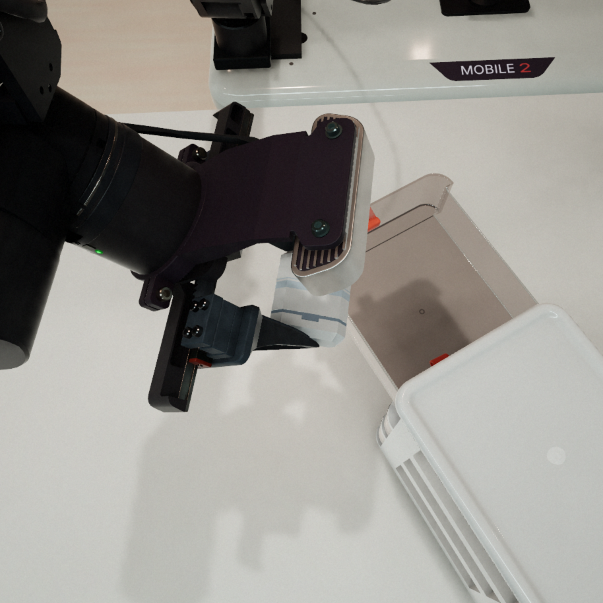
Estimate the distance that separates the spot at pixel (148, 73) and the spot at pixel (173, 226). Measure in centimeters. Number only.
161.6

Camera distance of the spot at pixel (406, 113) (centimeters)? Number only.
61.6

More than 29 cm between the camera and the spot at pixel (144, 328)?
Yes.

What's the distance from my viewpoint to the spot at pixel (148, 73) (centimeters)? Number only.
164.6

